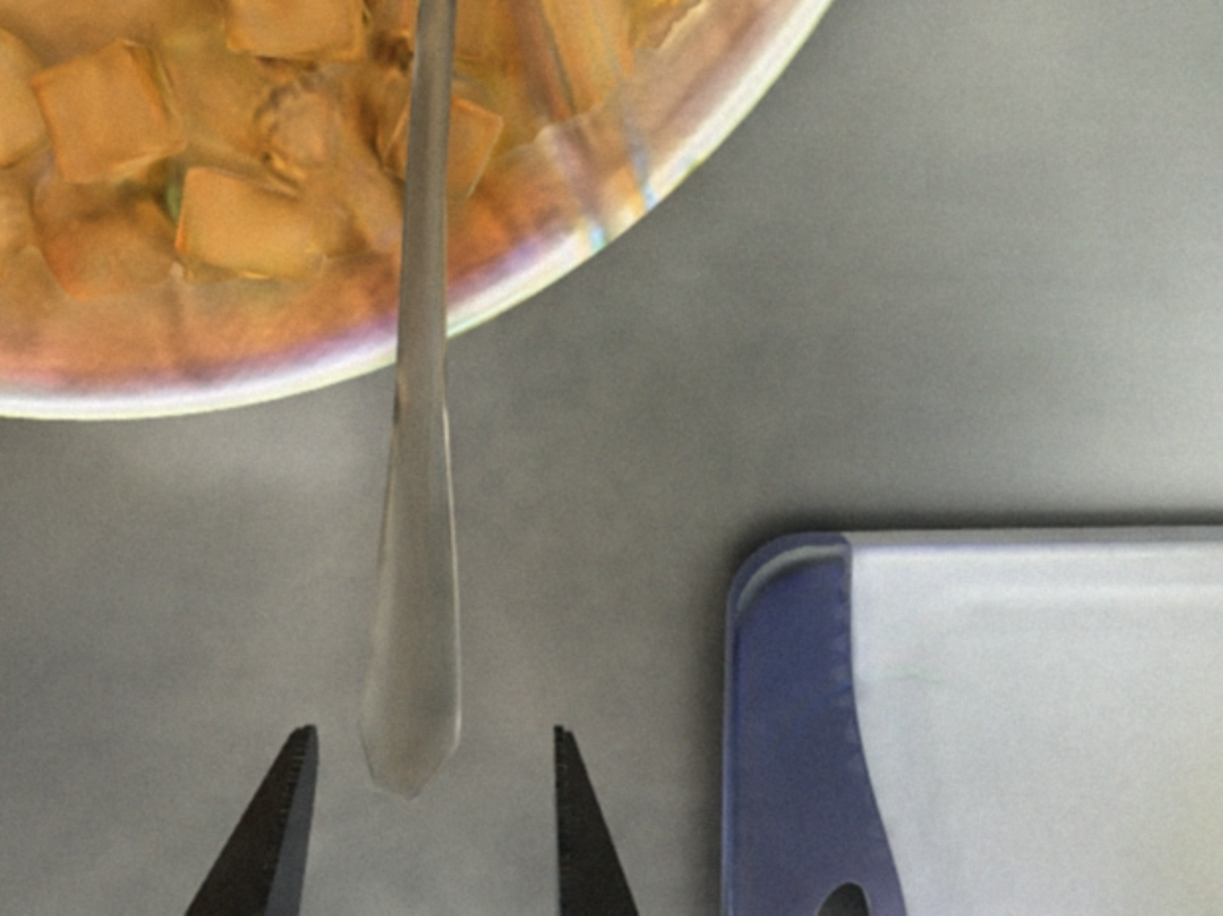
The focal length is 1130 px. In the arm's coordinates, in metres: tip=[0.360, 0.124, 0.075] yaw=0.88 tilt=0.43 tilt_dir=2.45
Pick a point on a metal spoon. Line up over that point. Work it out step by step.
Metal spoon: pixel (408, 721)
Where the gripper would land: (453, 618)
Offset right in the picture ≈ -0.006 m
Offset up in the picture ≈ -0.015 m
Picture right, in the arm's axes = (cos(yaw), sin(yaw)) = (cos(0.88), sin(0.88)) = (0.637, 0.771)
Picture up, in the arm's axes = (-sin(yaw), cos(yaw)) = (-0.771, 0.637)
Move = offset right × picture right + offset up × picture up = -0.006 × (0.637, 0.771) + (-0.015) × (-0.771, 0.637) = (0.008, -0.014) m
Goal = tip + move = (0.360, 0.124) + (0.008, -0.014) = (0.368, 0.110) m
Length of the move = √(0.008² + (-0.014)²) = 0.016 m
Lined up to begin with (within 0.02 m)? 0.016 < 0.02, so yes
